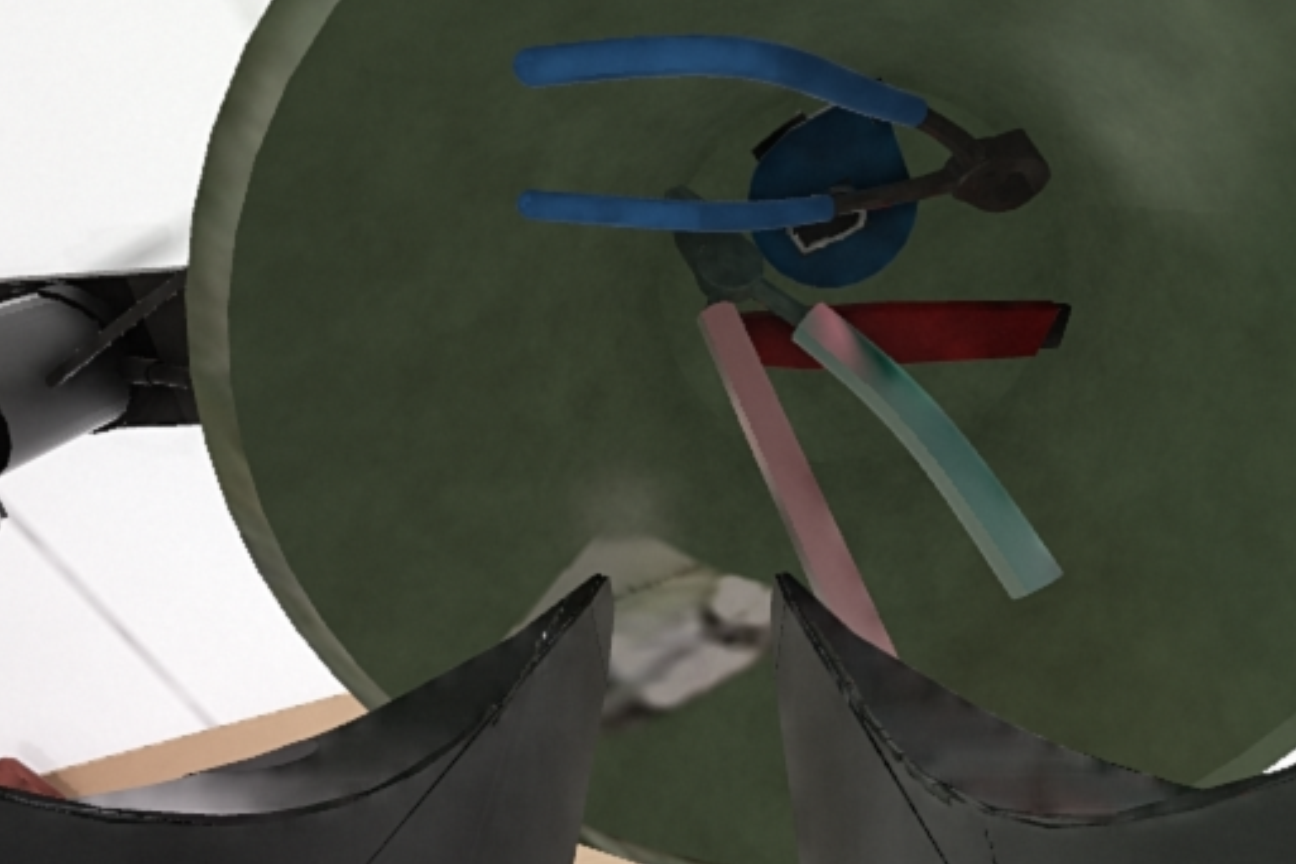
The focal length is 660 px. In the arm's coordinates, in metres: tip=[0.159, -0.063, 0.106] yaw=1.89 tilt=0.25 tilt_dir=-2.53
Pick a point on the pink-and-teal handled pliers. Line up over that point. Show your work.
Pink-and-teal handled pliers: pixel (867, 375)
Spot straight below the gripper: (727, 337)
Offset right in the image ≈ 0.050 m
Offset up in the image ≈ -0.011 m
Image right, in the arm's axes = (cos(yaw), sin(yaw)) = (cos(1.89), sin(1.89)) = (-0.314, 0.949)
Image up, in the arm's axes = (-sin(yaw), cos(yaw)) = (-0.949, -0.314)
Move = offset right × image right + offset up × image up = 0.050 × (-0.314, 0.949) + (-0.011) × (-0.949, -0.314) = (-0.005, 0.051) m
Goal = tip + move = (0.159, -0.063) + (-0.005, 0.051) = (0.154, -0.012) m
Length of the move = √((-0.005)² + 0.051²) = 0.051 m
Lined up to begin with (within 0.02 m)? 0.051 ≥ 0.02, so no
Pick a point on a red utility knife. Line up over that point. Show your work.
Red utility knife: pixel (1047, 327)
Spot straight below the gripper: (727, 337)
Offset right in the image ≈ 0.127 m
Offset up in the image ≈ -0.006 m
Image right, in the arm's axes = (cos(yaw), sin(yaw)) = (cos(1.89), sin(1.89)) = (-0.314, 0.949)
Image up, in the arm's axes = (-sin(yaw), cos(yaw)) = (-0.949, -0.314)
Move = offset right × image right + offset up × image up = 0.127 × (-0.314, 0.949) + (-0.006) × (-0.949, -0.314) = (-0.034, 0.122) m
Goal = tip + move = (0.159, -0.063) + (-0.034, 0.122) = (0.125, 0.059) m
Length of the move = √((-0.034)² + 0.122²) = 0.127 m
Lined up to begin with (within 0.02 m)? 0.127 ≥ 0.02, so no
